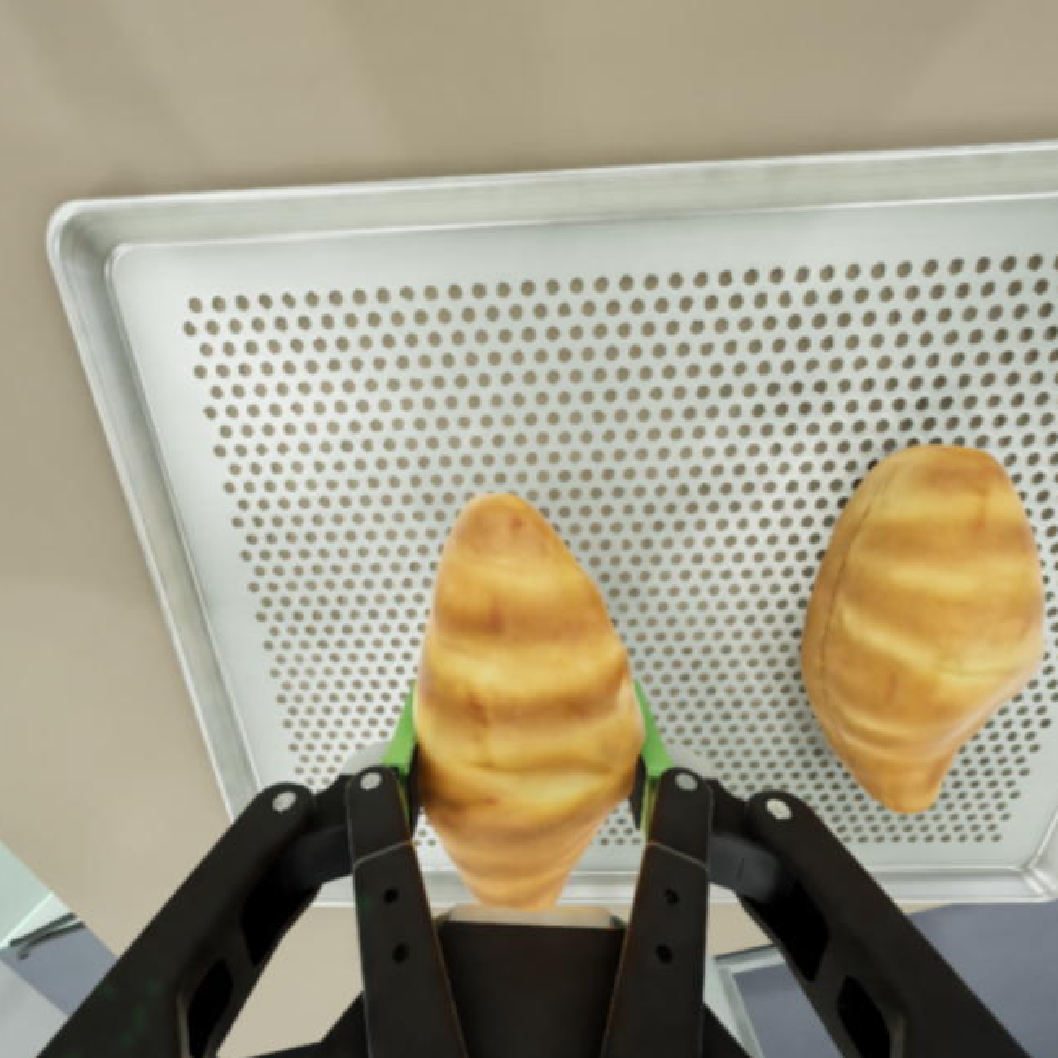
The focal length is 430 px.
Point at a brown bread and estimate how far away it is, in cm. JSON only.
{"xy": [534, 689], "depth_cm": 9.8}
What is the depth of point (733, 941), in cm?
24.3
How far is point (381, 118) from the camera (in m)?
0.130
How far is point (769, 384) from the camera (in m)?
0.151
